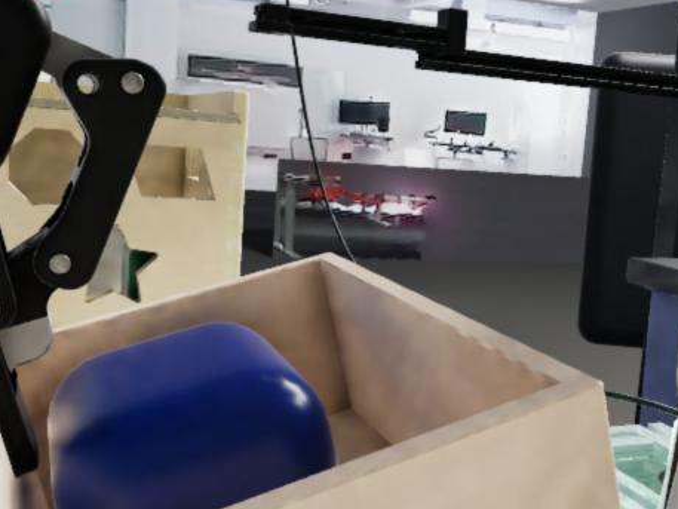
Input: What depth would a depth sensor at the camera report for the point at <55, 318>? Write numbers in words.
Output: forty-eight centimetres
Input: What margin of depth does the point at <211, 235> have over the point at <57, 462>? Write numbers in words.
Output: twenty-eight centimetres
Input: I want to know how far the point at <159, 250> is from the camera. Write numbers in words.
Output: forty-nine centimetres
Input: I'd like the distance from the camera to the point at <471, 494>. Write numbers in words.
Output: sixteen centimetres
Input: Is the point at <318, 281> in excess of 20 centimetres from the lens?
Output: yes
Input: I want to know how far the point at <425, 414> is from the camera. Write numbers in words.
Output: twenty-five centimetres
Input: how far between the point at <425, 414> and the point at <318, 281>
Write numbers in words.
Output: eight centimetres
